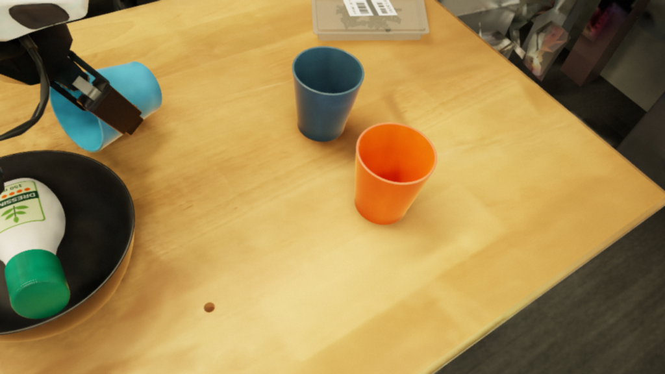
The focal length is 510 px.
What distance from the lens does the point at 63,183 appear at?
47.7 cm

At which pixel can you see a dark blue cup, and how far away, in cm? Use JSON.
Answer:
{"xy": [335, 95], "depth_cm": 51.9}

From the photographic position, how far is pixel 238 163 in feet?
1.833

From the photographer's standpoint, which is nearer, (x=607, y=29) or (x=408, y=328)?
(x=408, y=328)

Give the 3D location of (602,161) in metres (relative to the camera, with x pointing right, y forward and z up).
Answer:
(0.331, 0.626, 0.031)

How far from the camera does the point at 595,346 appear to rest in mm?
1282

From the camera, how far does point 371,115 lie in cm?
62.7

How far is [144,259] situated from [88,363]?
0.100m

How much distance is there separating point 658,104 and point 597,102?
13.66 inches

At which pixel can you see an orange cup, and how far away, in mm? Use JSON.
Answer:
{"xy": [386, 195], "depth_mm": 477}

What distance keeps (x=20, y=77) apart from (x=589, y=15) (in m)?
2.008

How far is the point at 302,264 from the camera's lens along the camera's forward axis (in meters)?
0.493

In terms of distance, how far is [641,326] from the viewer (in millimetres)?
1331

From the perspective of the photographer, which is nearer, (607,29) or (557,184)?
(557,184)

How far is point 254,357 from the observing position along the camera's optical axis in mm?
435

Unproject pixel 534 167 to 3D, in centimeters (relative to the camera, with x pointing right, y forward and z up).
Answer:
(23.9, 60.6, 2.3)

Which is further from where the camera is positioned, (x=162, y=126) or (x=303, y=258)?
(x=162, y=126)

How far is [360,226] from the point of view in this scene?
1.729 feet

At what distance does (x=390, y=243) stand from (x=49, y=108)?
40.8 centimetres
